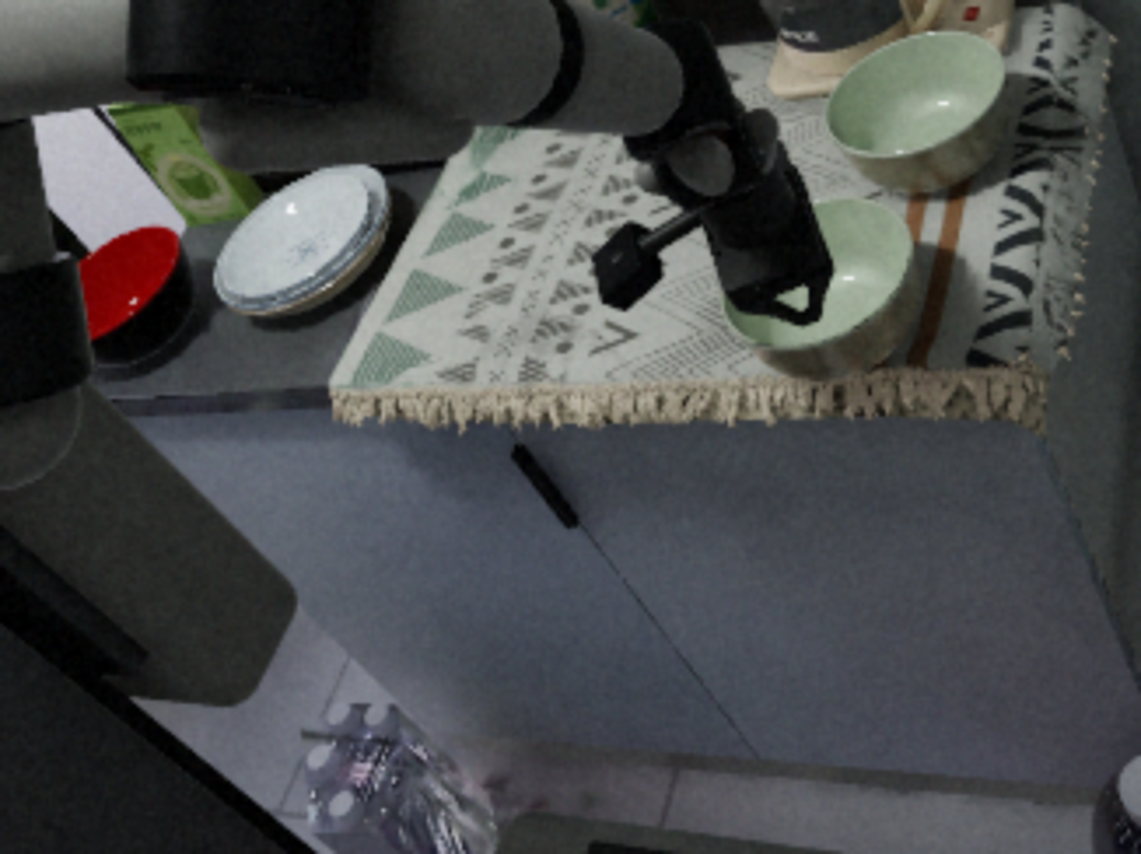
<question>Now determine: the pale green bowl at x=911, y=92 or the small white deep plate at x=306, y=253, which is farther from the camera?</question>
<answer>the small white deep plate</answer>
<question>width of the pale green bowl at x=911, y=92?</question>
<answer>15 centimeters</answer>
